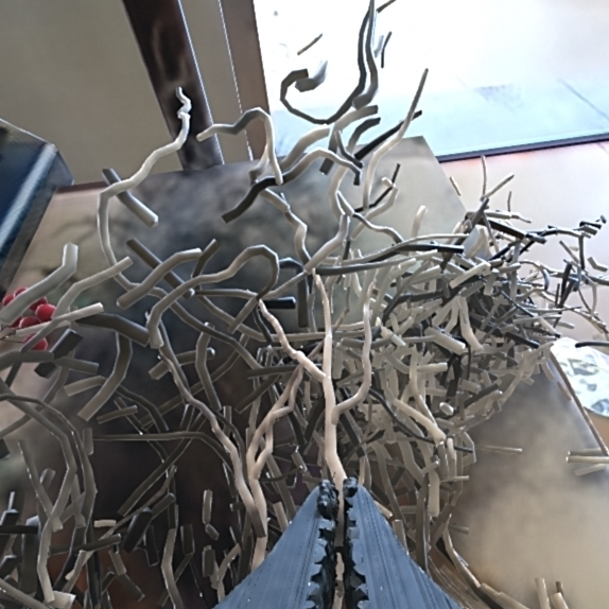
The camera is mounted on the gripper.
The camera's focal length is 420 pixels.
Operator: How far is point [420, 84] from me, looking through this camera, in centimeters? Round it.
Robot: Approx. 23 cm
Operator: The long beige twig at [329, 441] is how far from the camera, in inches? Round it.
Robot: Approx. 4 in
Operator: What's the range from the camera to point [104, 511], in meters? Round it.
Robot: Approx. 0.18 m
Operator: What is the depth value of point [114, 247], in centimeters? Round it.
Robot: Approx. 31 cm
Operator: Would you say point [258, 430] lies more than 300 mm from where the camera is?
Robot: No
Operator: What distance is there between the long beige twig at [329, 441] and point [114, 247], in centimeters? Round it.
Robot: Approx. 25 cm
